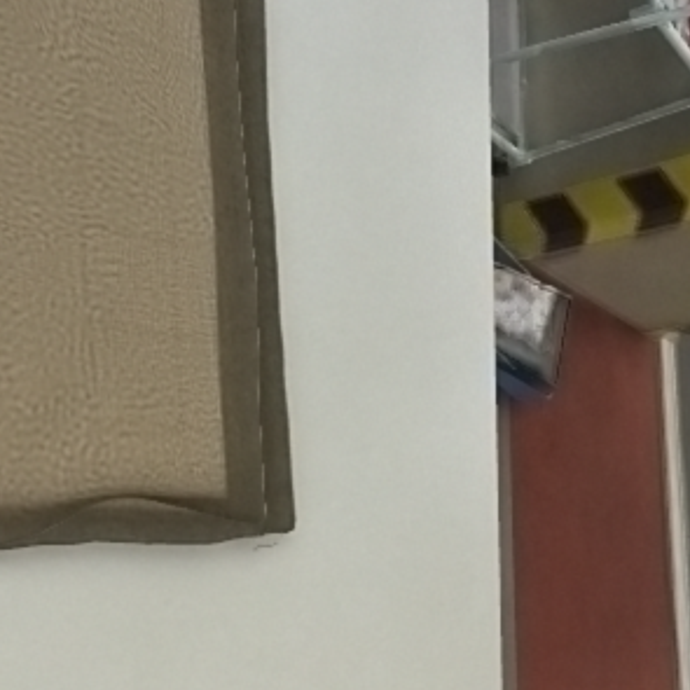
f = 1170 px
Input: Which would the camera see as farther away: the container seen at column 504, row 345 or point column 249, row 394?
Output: The container seen at column 504, row 345
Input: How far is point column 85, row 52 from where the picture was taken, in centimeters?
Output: 33.1 cm
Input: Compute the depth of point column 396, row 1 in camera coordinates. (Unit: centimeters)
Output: 49.2 cm
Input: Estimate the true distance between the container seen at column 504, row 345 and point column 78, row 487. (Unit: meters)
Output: 1.880 m
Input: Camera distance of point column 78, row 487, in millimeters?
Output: 301 mm
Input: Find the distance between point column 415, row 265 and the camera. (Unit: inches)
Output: 18.5 in
